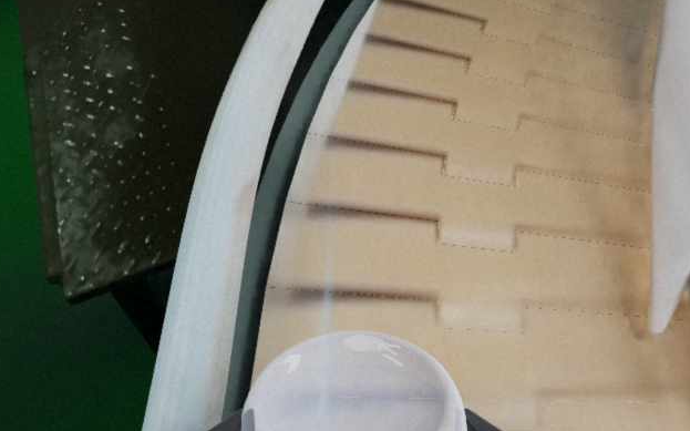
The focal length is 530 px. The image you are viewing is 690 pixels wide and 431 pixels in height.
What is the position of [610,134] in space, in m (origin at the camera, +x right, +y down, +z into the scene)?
(0.134, -0.041, 0.266)

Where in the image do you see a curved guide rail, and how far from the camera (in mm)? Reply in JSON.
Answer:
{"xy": [201, 278], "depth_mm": 152}

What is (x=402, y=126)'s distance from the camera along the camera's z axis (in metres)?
0.267

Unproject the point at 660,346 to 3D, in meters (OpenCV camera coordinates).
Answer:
(0.120, 0.050, 0.202)

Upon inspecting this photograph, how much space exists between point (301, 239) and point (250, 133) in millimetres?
58

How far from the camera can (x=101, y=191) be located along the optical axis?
655 mm

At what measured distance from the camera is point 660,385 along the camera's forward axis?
193 mm

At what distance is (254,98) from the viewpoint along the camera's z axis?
196 mm

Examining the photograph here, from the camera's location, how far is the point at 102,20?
0.852m

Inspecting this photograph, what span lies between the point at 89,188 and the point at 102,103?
0.152 m

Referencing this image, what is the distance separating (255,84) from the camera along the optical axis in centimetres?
19.9

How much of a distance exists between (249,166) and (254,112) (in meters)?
0.024

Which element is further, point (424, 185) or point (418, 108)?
point (418, 108)

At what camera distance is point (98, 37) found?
0.828 meters

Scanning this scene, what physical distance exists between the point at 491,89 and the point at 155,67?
0.638 meters

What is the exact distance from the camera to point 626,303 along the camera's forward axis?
0.212 metres

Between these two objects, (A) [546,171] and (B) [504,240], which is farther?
(A) [546,171]

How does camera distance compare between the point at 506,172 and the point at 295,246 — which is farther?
the point at 506,172
